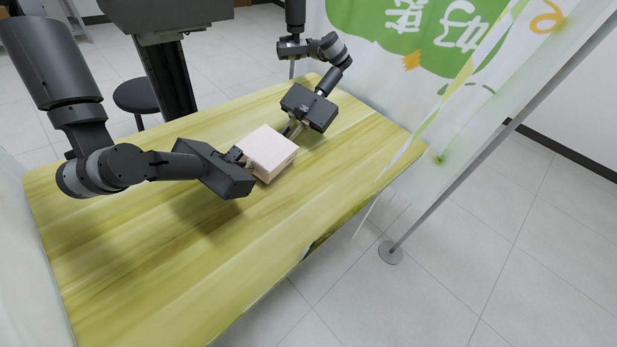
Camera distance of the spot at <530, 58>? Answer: Estimated at 60.7 cm.
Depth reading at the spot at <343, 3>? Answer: I'd say 87.2 cm.
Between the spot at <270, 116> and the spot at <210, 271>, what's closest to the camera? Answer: Should be the spot at <210, 271>.
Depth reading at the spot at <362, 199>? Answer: The spot at <362, 199> sits about 67.2 cm away.
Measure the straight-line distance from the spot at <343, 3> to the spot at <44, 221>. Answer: I get 105.0 cm.
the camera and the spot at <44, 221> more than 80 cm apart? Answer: Nope
